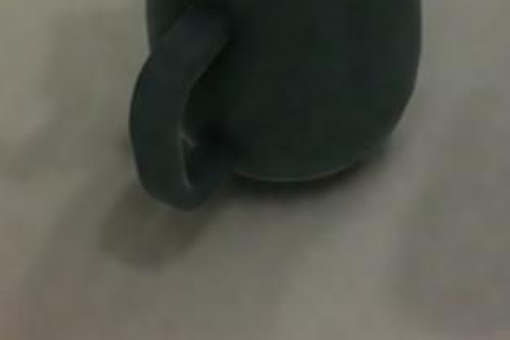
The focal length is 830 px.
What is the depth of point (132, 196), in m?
0.280
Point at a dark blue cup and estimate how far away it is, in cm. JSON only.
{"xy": [354, 2], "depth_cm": 22.7}
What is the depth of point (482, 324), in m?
0.233
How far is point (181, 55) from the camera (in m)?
0.216
